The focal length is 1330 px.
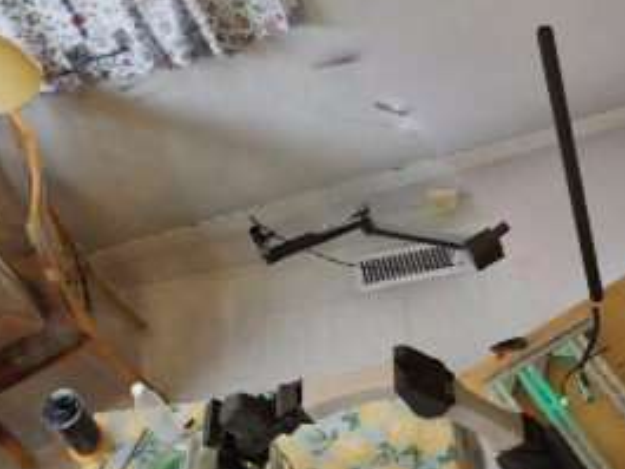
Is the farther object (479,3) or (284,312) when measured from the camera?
(284,312)

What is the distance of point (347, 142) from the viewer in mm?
4147

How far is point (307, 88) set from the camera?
3.96m

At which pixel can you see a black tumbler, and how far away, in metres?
(97,437), 3.022 metres

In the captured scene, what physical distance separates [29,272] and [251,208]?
75.9 cm

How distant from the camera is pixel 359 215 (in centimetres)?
284.4

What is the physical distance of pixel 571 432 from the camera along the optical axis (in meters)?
2.63

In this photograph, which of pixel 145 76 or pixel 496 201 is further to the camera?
pixel 496 201

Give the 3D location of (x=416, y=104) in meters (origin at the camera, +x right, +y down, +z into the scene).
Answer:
(0.315, -0.394, 4.055)

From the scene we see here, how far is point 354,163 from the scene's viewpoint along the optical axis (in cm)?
422.1

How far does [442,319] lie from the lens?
3937mm

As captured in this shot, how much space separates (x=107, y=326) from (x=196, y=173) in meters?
0.57

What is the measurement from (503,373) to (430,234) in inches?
12.96

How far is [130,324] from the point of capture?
4.27 metres

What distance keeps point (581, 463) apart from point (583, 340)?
0.939 ft

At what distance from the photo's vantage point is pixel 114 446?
10.017 feet

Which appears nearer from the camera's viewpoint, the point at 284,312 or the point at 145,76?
the point at 145,76

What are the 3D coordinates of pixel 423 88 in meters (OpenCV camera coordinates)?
(0.332, -0.439, 4.007)
